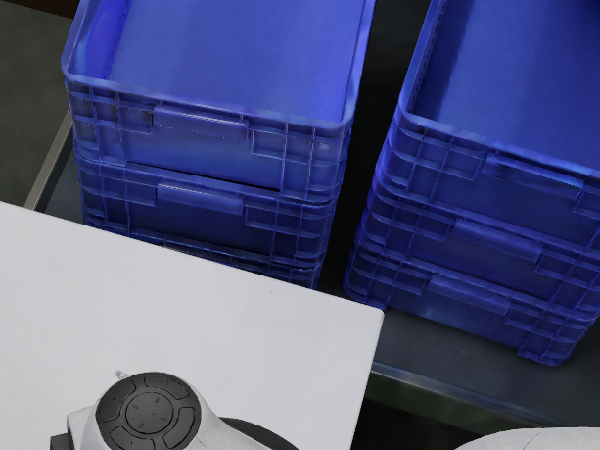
3D distance between pixel (279, 143) and the crate at (232, 46) (m):
0.24
the crate at (232, 46) camera range (m):
1.60
pixel (289, 179) to pixel (576, 171) straight line (m):
0.32
pixel (410, 197) distance from viewpoint (m):
1.52
farther from viewpoint pixel (417, 421) vs pixel (576, 171):
pixel (417, 421)
pixel (410, 197) distance from pixel (363, 301) (m):
0.32
pixel (581, 361) depth (m):
1.81
